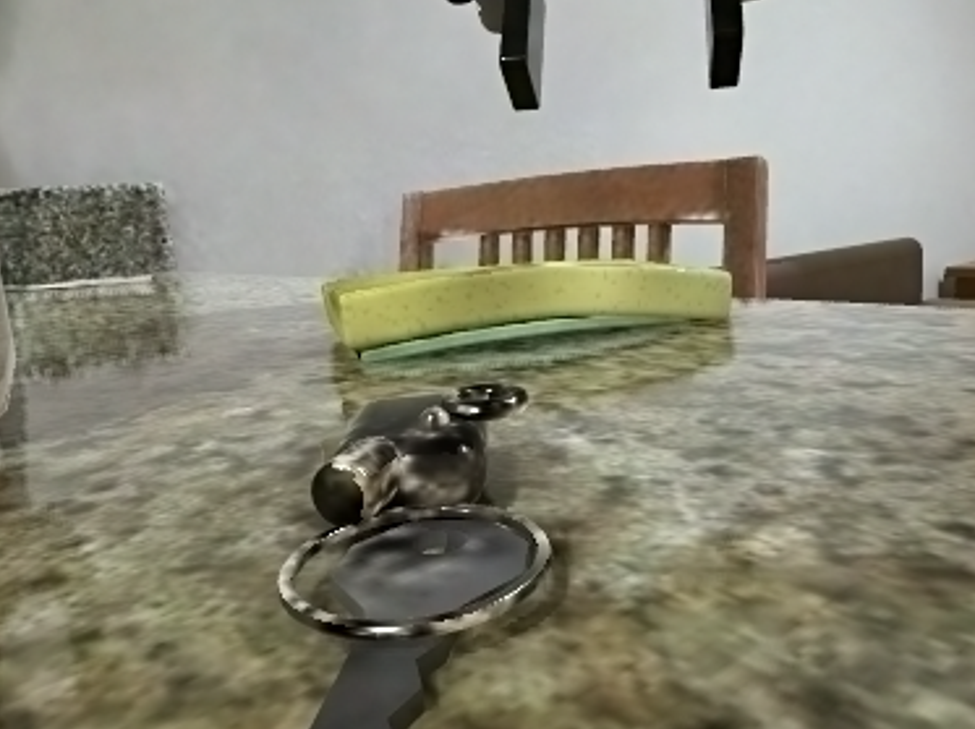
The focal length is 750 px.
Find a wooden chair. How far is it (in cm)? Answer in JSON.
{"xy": [738, 189], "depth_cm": 73.4}
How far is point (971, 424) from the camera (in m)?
0.11
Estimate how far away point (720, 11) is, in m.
0.18
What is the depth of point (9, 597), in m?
0.08
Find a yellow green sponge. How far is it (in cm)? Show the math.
Position in the image: (484, 312)
Endpoints: (332, 324), (731, 274)
Apparent size = sqrt((731 - 332)**2 + (324 - 274)**2) = 402 px
Real size ~ 11.3 cm
Distance = focal length * real size / apparent size = 750 * 11.3 / 402 = 21.1 cm
